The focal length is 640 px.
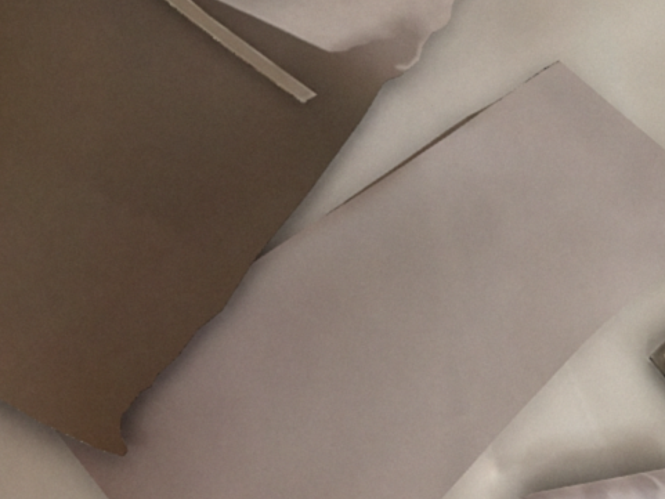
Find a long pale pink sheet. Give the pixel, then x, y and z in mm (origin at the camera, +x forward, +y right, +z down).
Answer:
[299,498], at (167, -8, 64)

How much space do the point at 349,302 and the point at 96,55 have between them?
117 millimetres

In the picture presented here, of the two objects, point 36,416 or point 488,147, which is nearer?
point 36,416

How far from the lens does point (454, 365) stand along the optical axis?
0.19 m

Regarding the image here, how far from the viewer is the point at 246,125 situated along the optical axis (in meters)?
0.22

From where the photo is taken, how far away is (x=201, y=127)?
0.721ft

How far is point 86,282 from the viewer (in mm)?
191

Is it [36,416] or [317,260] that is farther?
[317,260]

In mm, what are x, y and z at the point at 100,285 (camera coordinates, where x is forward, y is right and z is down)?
(191, -60, 10)

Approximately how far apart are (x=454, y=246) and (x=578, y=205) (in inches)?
2.03

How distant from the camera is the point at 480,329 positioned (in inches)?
7.56

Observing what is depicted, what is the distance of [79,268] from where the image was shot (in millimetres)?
193

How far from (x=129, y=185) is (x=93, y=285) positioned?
3.3cm

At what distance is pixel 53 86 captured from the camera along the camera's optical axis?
22.4 cm

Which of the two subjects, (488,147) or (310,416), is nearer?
(310,416)

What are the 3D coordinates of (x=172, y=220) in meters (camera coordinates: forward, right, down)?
(0.202, -0.044, -0.008)

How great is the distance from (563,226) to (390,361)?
3.14 inches

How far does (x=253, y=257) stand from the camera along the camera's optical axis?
19.6 cm
